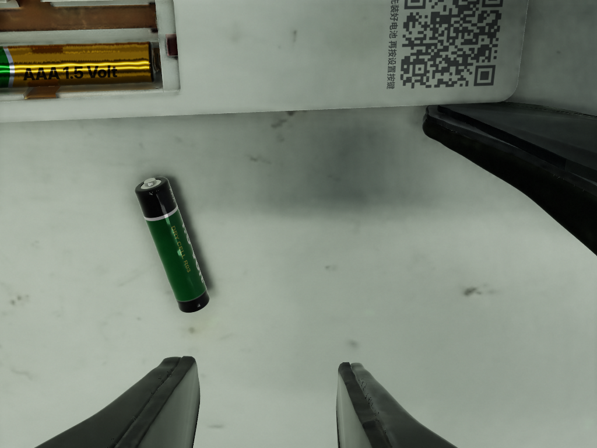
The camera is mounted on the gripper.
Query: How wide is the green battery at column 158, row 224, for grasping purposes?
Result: Just about 1.0 centimetres.
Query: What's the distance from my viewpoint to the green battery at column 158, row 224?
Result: 19.8 centimetres, roughly.
